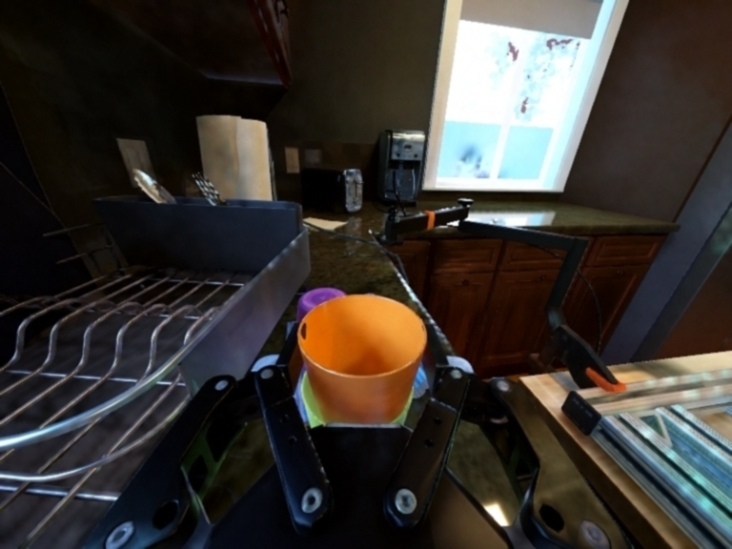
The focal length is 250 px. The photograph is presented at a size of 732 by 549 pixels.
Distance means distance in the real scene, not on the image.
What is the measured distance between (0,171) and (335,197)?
0.804 m

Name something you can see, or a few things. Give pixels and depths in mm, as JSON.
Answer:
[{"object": "orange plastic cup", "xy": [374, 378], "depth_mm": 116}, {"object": "coffee maker", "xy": [399, 141], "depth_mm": 1157}, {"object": "cutlery box", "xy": [218, 233], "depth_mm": 369}, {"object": "metal spoon", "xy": [145, 181], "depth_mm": 355}, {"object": "toaster", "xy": [334, 185], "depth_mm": 1001}]

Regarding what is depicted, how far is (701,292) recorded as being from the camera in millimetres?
1106

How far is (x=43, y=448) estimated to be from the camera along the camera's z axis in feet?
0.635

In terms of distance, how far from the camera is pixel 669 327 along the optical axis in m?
1.202

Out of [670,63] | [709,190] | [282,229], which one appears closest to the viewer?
[282,229]

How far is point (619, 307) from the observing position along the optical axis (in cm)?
131.7

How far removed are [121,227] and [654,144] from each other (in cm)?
202.4

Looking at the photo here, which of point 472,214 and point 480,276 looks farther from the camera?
point 472,214

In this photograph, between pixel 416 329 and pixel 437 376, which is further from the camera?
pixel 416 329

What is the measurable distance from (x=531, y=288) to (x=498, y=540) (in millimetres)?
1305

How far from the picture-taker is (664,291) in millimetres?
1213

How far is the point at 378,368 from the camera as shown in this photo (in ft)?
0.657

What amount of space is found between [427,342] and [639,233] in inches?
63.55

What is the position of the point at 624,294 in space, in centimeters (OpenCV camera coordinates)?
(134.9, 10.2, 128.7)

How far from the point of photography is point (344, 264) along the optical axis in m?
0.570

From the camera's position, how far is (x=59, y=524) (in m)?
0.155

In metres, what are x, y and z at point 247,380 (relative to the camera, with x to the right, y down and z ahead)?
(-0.056, 0.051, 0.117)
